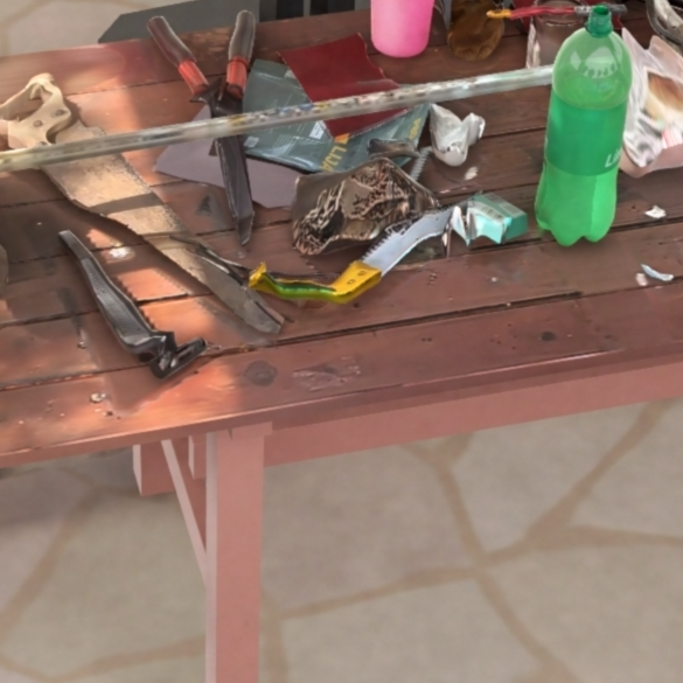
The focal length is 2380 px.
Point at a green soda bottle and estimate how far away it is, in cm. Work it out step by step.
Position in the image: (598, 74)
Endpoints: (546, 133), (622, 143)
Size in pixels = √((622 − 546)² + (143 − 133)²) = 77 px
Actual size ≈ 9.5 cm
Distance = focal length × actual size / size in pixels = 2380 × 9.5 / 77 = 293.6 cm
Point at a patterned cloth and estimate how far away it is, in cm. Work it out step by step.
Position in the image: (390, 192)
Endpoints: (292, 220), (425, 188)
Size in pixels = √((425 − 292)² + (220 − 188)²) = 137 px
Actual size ≈ 17.9 cm
Distance = focal length × actual size / size in pixels = 2380 × 17.9 / 137 = 311.0 cm
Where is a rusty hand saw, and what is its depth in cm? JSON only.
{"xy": [148, 215], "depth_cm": 304.4}
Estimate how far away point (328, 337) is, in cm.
290.6
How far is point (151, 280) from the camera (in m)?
2.972
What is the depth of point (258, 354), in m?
2.878
